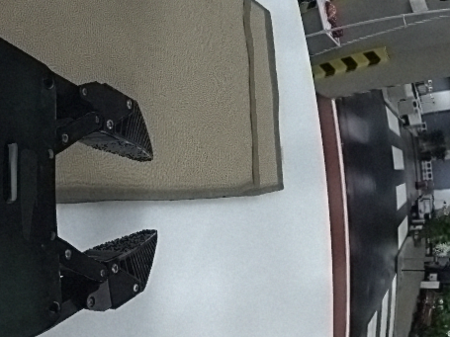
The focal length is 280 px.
In gripper terms, how much left/right and up/down until the tool tip points at the spot at pixel (x=212, y=43) in cm? Round it. Format: JSON Count left and down as positive.
=> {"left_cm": -2, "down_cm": -19}
to reach the spot at pixel (x=267, y=326) the gripper should move how much each direction in its frame
(in cm) Round it. Format: JSON Use signs: + is left and down and forward.
=> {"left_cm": -8, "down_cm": 20, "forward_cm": 20}
Is the spot at pixel (x=145, y=319) further left than the gripper is? Format: JSON
=> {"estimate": true}
